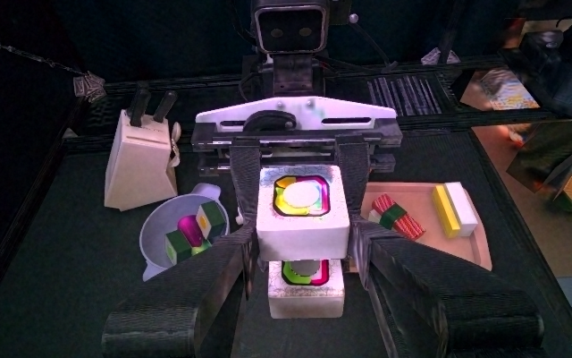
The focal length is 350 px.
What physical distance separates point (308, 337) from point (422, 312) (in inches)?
14.56

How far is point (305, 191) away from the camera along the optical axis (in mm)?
152

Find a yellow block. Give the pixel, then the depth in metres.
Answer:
(451, 232), 0.471 metres

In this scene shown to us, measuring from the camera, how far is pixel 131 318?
76 millimetres

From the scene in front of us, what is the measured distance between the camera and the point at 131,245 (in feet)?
1.694

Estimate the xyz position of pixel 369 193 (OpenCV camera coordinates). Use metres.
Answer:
(0.130, 0.023, 0.547)

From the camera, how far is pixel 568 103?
2.013ft

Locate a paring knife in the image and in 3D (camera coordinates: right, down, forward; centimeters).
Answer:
(172, 95), at (-15.9, -11.8, 49.3)

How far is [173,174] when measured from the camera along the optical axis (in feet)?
1.910

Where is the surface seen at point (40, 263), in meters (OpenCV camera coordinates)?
(-0.354, 0.122, 0.506)

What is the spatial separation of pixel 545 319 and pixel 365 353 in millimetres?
219

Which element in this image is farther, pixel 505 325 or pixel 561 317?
pixel 561 317

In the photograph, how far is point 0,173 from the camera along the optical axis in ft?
1.740

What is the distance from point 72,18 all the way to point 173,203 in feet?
1.443

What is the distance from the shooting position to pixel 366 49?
0.771m

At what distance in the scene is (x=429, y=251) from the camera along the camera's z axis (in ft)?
0.347

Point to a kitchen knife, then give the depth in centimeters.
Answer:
(137, 120), 48.0 centimeters

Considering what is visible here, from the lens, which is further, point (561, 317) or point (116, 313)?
point (561, 317)

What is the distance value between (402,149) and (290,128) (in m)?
0.405

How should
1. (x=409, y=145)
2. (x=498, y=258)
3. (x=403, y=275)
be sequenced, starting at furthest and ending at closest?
1. (x=409, y=145)
2. (x=498, y=258)
3. (x=403, y=275)
